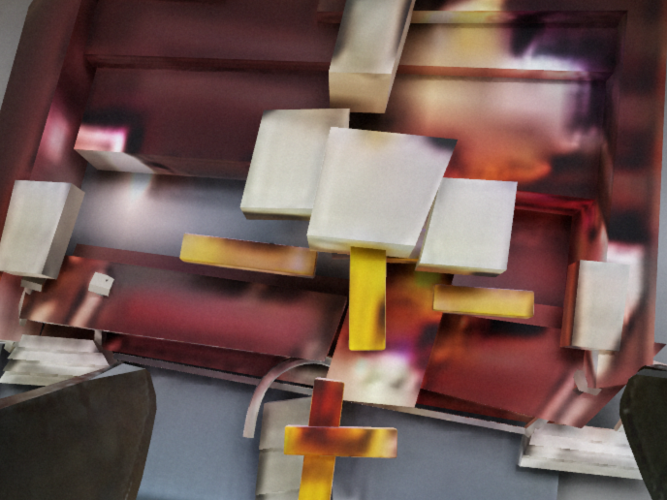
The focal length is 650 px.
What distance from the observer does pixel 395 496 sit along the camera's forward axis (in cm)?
20.4

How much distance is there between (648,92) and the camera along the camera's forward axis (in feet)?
0.632

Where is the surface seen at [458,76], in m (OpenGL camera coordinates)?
(0.040, 0.056, -0.209)

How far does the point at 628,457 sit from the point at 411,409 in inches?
2.65

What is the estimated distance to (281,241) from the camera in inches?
8.69

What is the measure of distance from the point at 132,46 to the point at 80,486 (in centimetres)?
15.7

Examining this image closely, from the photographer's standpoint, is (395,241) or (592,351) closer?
(395,241)

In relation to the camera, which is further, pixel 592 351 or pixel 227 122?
pixel 227 122

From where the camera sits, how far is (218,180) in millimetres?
225

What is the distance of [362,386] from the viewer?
0.559ft

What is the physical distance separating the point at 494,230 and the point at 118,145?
0.395ft

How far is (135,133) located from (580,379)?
0.154 metres

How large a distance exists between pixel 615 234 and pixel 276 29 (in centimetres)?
11.9

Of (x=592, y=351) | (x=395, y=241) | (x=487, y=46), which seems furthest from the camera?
(x=487, y=46)

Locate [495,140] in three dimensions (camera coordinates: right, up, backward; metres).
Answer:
(0.051, 0.034, -0.204)

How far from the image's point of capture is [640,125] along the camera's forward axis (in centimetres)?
19.1

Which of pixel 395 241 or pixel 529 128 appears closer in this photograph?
pixel 395 241

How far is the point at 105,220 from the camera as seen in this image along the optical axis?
0.732ft

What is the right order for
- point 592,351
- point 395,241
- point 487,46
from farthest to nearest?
point 487,46 → point 592,351 → point 395,241

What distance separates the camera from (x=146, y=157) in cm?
20.9

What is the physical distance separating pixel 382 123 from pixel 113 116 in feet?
0.281

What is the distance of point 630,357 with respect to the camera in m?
0.178

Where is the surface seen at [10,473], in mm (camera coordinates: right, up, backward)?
(-34, -23, -68)
